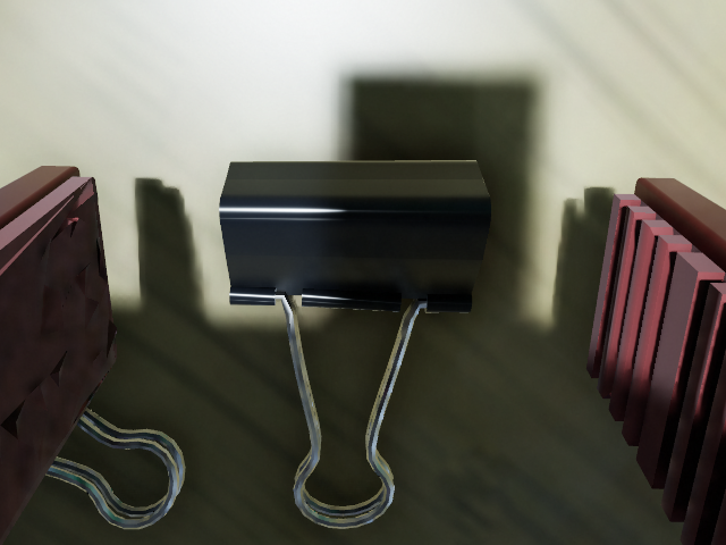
Which is farther from the spot the photo was taken from, point 83,337 or the binder clip seen at 352,239? the binder clip seen at 352,239
depth from camera for point 641,424 About 6.7 cm from the camera.
Where along the depth axis is point 445,184, counting from the camera? I'd estimate 9.1 cm.
Guess how far point 161,514 is from the lens. The depth is 10.8 cm.
Report the depth value at point 290,283. 10.0 cm, roughly.
